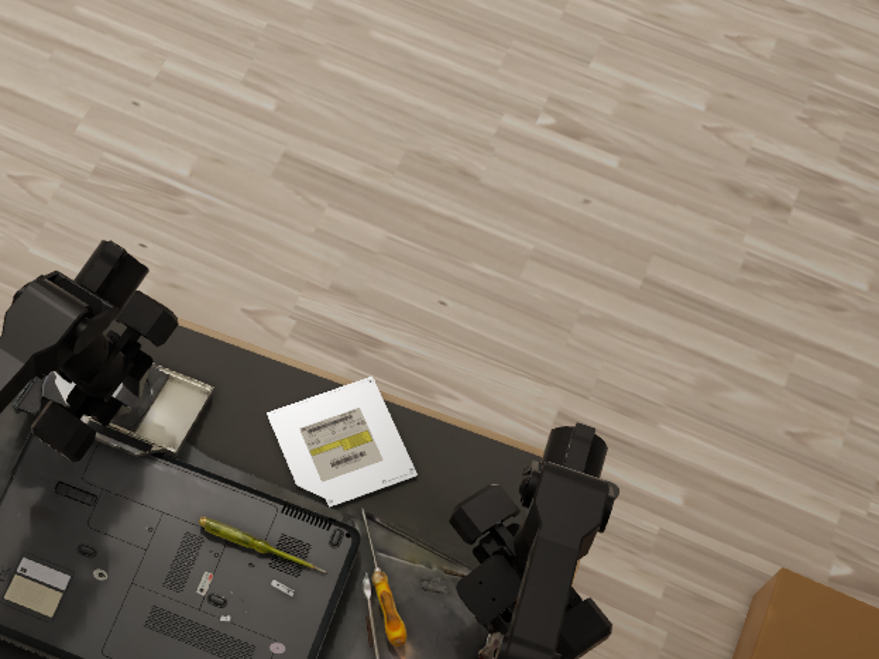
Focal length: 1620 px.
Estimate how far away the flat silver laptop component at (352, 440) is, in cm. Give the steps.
Physical size ≈ 13.0 cm
Edges: (287, 464), (394, 425)
Apparent size = sqrt((394 - 287)^2 + (464 - 425)^2) = 114 px
Distance = focal length * physical size / apparent size = 1620 * 13.0 / 114 = 184.7 cm
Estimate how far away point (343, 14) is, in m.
2.445
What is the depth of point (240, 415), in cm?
182.9
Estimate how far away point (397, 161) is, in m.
2.326
